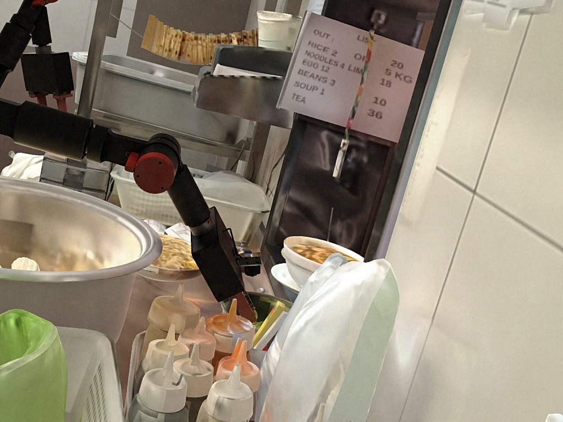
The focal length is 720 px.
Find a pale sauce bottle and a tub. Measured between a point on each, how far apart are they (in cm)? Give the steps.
Pale sauce bottle: pixel (220, 400), depth ≈ 78.2 cm
Tub: pixel (269, 33), depth ≈ 178.0 cm
Gap in the image plane ≈ 64.2 cm
Depth gap = 178.0 - 78.2 = 99.8 cm
Total distance = √(gap in the image plane² + depth gap²) = √(64.2² + 99.8²) = 118.7 cm
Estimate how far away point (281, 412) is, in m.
0.84
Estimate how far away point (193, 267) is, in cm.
144.5
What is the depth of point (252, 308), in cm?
116.6
